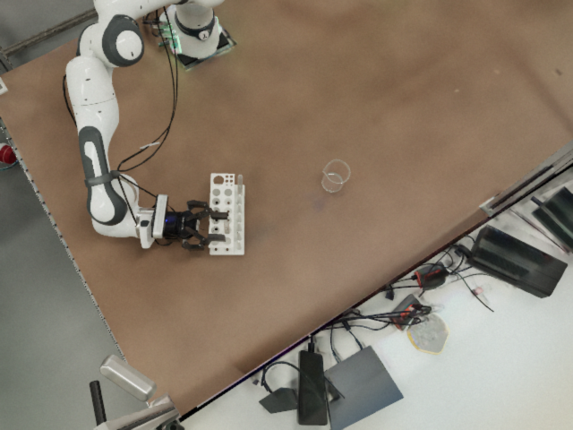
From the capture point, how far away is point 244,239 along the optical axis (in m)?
1.621

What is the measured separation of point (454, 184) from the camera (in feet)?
5.703

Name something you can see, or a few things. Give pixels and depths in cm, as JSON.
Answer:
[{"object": "glass beaker", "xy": [333, 177], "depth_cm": 170.5}]

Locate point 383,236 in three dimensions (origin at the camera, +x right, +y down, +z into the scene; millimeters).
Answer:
(302, 68, 1664)

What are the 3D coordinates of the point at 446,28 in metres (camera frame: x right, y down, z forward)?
(0.573, -0.669, 1.918)

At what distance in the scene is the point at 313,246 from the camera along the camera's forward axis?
64.33 inches

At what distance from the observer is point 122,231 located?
4.870 ft

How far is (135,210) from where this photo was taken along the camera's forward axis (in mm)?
1490

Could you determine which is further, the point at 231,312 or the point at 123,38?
the point at 231,312

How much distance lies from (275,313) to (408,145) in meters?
0.705

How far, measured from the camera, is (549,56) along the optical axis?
6.306 feet

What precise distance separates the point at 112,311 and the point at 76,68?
2.194 feet

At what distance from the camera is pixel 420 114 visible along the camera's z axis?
1804 mm

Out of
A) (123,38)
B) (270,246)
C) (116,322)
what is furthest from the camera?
(270,246)

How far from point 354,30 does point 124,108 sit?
834mm

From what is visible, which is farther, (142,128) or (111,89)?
(142,128)

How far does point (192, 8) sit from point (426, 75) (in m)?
0.820

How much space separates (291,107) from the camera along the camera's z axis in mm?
1768
